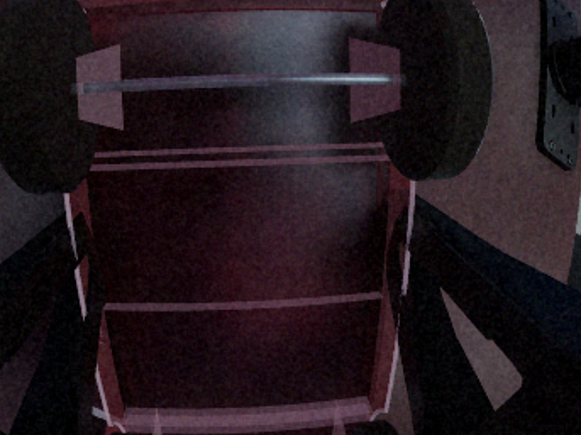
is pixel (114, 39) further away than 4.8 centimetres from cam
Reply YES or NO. YES.
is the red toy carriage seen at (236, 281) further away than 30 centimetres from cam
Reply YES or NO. NO.
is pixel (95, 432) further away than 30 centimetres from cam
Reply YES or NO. NO.
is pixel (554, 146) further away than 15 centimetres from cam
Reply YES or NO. YES.
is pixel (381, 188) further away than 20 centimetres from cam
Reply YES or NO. NO.
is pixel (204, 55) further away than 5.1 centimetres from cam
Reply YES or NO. YES.
